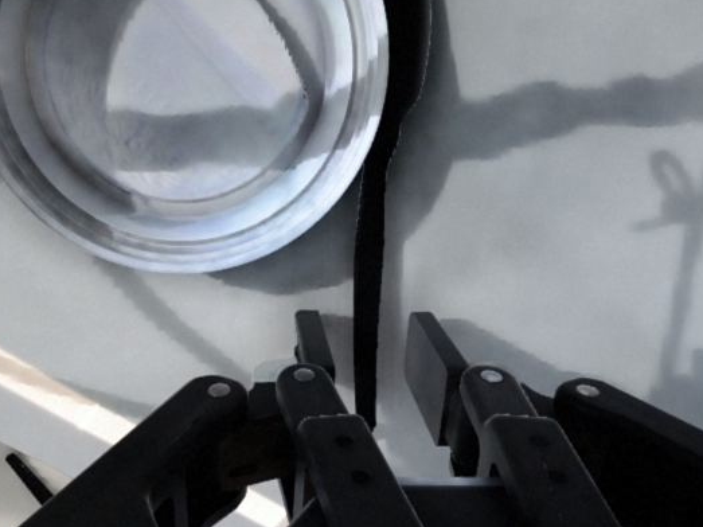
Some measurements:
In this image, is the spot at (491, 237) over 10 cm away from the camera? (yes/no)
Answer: yes
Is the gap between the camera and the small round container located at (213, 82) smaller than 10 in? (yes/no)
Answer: yes
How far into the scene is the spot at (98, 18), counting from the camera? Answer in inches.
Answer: It's about 5.2 in away.
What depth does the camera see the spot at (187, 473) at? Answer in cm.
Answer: Roughly 12.2 cm from the viewpoint.
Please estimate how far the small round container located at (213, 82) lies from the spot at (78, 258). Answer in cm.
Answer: Estimated: 5.9 cm.
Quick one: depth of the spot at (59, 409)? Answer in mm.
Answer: Looks like 160 mm.
